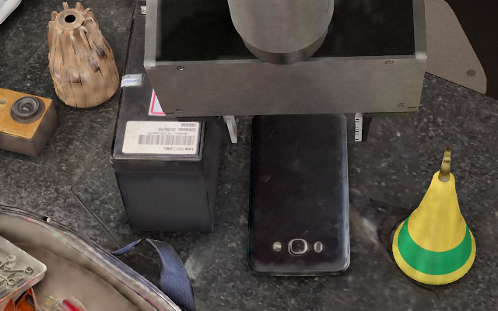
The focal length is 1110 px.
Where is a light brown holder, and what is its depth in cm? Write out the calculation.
Pixel: (91, 61)
Edges: (65, 2), (93, 106)
Size in pixels = sqrt((93 - 65)^2 + (106 - 2)^2) = 108 px
Actual size ≈ 9.0 cm
Depth = focal length * actual size / size in pixels = 1110 * 9.0 / 108 = 92.5 cm
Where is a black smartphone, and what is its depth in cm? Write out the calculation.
Pixel: (296, 155)
Edges: (249, 194), (348, 194)
Size in pixels = 348 - 249 = 99 px
Actual size ≈ 7.6 cm
Depth = focal length * actual size / size in pixels = 1110 * 7.6 / 99 = 85.2 cm
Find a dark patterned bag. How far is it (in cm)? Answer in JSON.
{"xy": [22, 224], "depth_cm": 77.8}
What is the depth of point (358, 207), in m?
0.850
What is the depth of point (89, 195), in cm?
87.1
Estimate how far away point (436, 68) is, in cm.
158.8
